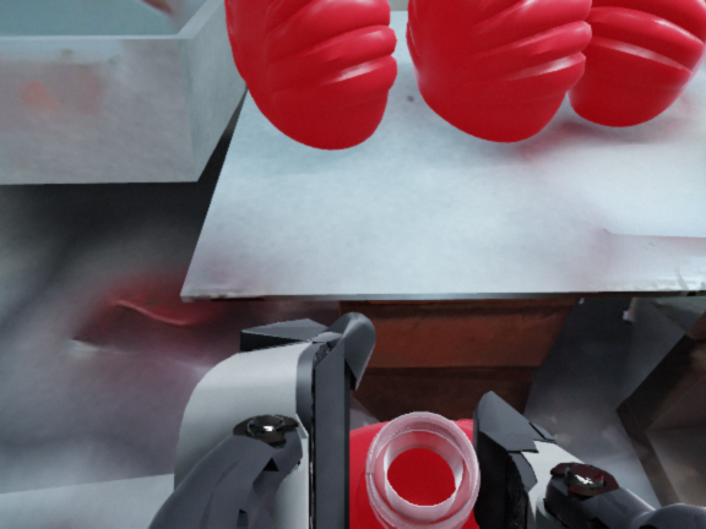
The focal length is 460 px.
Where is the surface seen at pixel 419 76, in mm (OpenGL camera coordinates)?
(48, 133, -322)

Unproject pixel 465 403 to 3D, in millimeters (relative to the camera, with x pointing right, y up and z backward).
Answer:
(69, -86, -278)

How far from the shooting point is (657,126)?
0.318 meters

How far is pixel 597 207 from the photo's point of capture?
0.262 meters

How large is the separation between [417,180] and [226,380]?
231mm

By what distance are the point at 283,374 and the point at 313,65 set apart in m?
0.216

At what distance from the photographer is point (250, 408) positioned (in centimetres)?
7.3

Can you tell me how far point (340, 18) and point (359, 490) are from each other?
0.225m

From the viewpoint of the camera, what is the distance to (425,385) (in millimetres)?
273

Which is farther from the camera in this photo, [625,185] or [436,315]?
[625,185]

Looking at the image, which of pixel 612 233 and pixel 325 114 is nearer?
pixel 612 233

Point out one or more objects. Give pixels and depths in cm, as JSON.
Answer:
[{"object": "brown block", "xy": [439, 330], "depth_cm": 24.5}]

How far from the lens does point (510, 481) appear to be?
0.281 feet

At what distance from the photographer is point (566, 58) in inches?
10.12

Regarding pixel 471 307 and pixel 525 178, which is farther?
pixel 525 178

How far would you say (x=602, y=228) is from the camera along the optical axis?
25.0 centimetres

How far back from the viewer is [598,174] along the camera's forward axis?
11.15 inches

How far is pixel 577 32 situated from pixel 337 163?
0.159 metres
